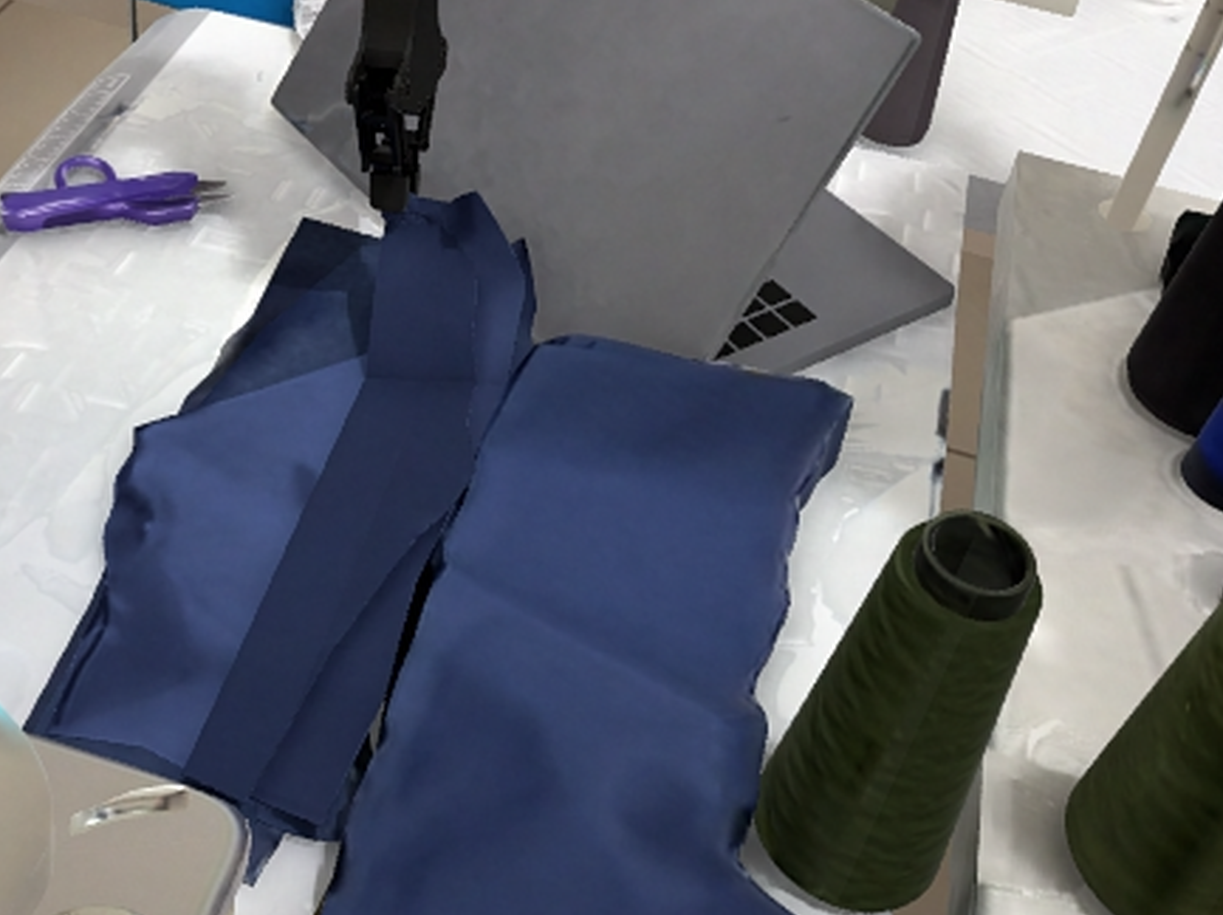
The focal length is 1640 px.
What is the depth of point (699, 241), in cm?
75.0
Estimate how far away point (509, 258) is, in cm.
76.4
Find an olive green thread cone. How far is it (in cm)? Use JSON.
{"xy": [888, 715], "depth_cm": 53.1}
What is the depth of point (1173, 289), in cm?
75.4
